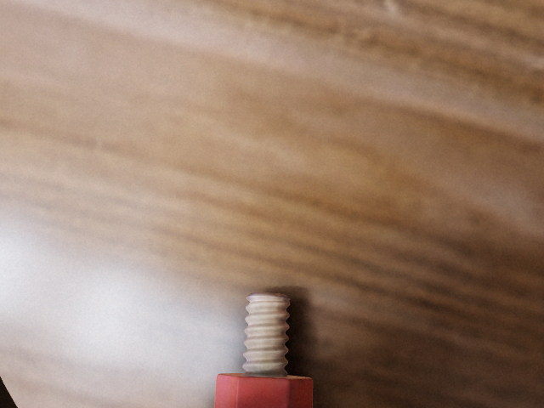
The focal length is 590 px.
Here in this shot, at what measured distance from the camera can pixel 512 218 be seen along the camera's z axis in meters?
0.16

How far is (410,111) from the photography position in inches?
6.38

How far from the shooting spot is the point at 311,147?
0.16 meters

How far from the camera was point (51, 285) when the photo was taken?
16.5 centimetres

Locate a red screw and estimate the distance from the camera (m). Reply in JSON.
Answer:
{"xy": [274, 388], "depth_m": 0.140}

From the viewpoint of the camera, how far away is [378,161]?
0.16 m

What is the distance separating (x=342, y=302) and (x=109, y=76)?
0.09 m

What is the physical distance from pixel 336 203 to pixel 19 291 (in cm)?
9.2

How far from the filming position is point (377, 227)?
6.38 inches

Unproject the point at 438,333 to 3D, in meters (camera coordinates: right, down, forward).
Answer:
(0.046, 0.036, 0.161)

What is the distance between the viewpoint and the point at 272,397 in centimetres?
14.0

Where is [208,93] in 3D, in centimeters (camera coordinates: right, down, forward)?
(-1.8, -3.1, 16.4)

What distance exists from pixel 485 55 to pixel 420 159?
3.4 centimetres

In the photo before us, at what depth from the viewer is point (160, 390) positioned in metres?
0.16
